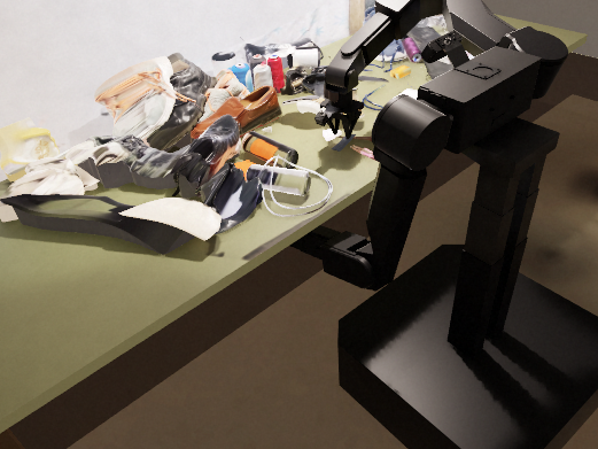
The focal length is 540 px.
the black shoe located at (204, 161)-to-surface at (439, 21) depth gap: 0.68 m
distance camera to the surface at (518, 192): 1.25 m
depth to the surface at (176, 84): 1.57 m
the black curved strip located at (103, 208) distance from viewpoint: 1.30 m
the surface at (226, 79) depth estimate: 1.65 m
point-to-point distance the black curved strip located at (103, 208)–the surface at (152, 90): 0.40 m
